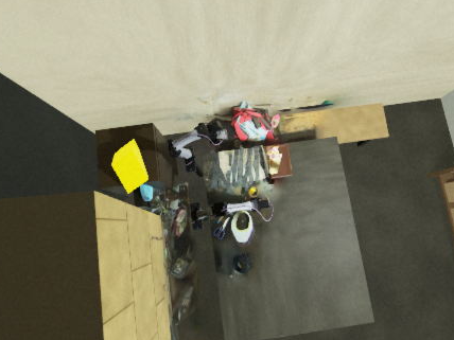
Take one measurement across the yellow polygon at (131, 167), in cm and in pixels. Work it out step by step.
Actual size: about 31.5 cm
Opposite edges: (120, 148), (141, 184)
Size in the image = sqrt((141 - 120)^2 + (184 - 148)^2) = 42 px
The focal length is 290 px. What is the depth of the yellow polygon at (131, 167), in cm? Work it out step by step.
Distance from the camera = focal length * actual size / size in the image = 290 * 31.5 / 42 = 217.5 cm
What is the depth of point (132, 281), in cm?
166.0
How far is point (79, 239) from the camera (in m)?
1.33
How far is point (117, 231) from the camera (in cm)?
155.3
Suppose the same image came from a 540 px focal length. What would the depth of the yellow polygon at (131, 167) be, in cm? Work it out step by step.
Distance from the camera = focal length * actual size / size in the image = 540 * 31.5 / 42 = 405.0 cm
